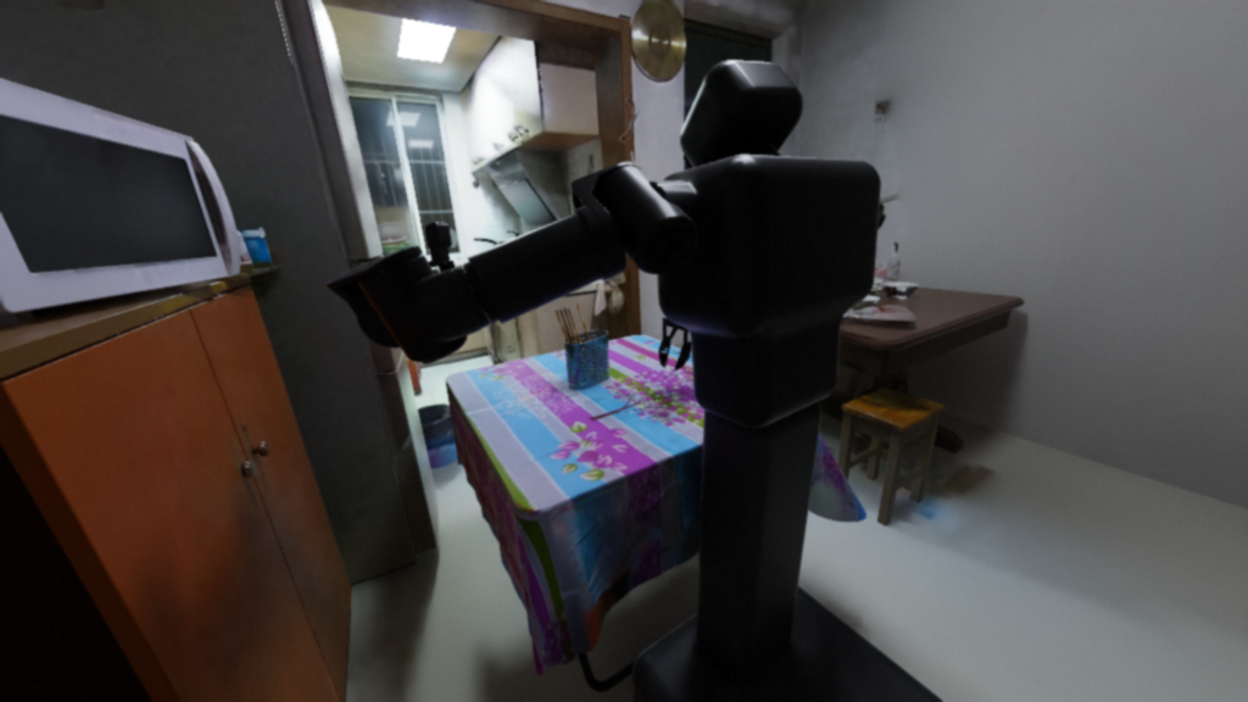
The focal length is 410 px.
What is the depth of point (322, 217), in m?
1.110
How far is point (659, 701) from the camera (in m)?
0.799
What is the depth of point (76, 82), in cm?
87.4
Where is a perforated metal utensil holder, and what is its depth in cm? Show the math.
Position in the image: (592, 352)
Opposite edges: (585, 332), (588, 388)
Apparent size = √((588 - 585)² + (388 - 332)²) = 56 px
True size ≈ 17.2 cm
Distance = focal length × true size / apparent size = 410 × 17.2 / 56 = 125.9 cm
